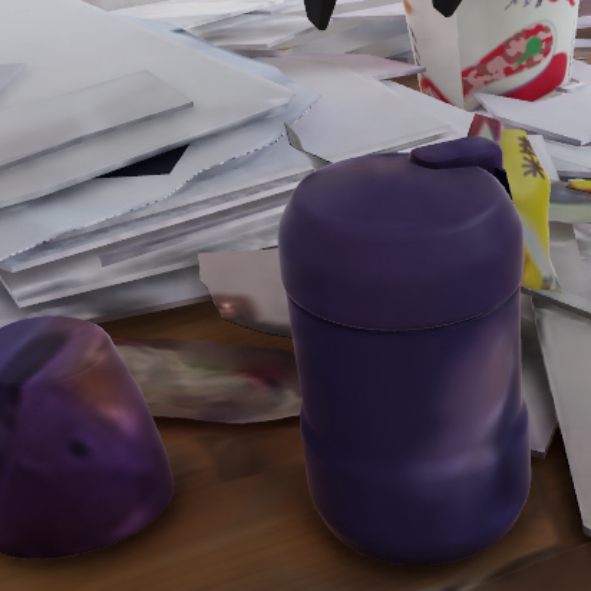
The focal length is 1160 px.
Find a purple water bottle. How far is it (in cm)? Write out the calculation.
Location: (433, 423)
Opposite edges: (301, 432), (529, 417)
Size in pixels = √((529 - 301)² + (432 - 417)²) = 228 px
Physical size ≈ 7.3 cm
Distance from the camera = focal length · physical size / size in pixels = 1160 · 7.3 / 228 = 37.1 cm
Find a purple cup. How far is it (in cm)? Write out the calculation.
Location: (79, 438)
Opposite edges: (42, 317), (84, 553)
Size in pixels = √((84 - 42)² + (553 - 317)²) = 240 px
Physical size ≈ 8.1 cm
Distance from the camera = focal length · physical size / size in pixels = 1160 · 8.1 / 240 = 39.1 cm
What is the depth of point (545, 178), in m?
0.47
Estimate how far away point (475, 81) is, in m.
0.73
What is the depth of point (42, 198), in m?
0.53
